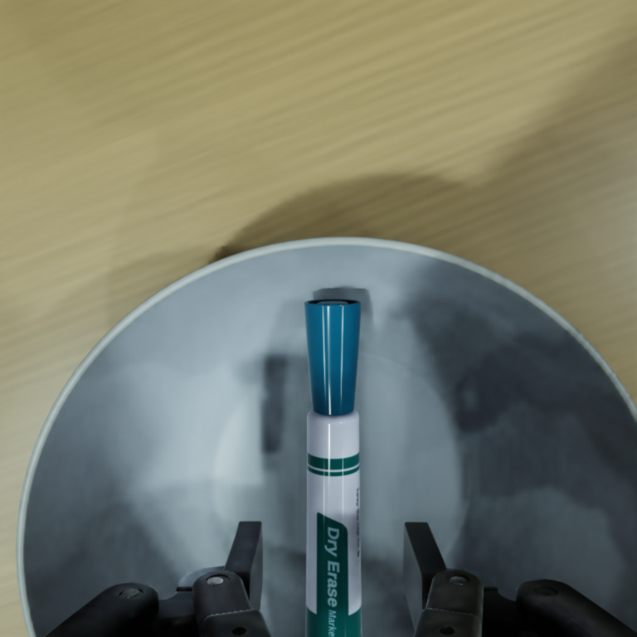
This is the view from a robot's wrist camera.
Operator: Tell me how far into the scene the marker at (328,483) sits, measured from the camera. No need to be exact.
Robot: around 20 centimetres
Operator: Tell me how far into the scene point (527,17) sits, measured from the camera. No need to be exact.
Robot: around 22 centimetres
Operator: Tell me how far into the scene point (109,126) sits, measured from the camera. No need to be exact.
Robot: around 23 centimetres
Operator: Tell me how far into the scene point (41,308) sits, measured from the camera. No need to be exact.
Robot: around 23 centimetres
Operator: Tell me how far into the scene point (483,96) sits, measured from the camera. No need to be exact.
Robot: around 23 centimetres
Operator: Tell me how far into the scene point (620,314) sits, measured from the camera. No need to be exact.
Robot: around 23 centimetres
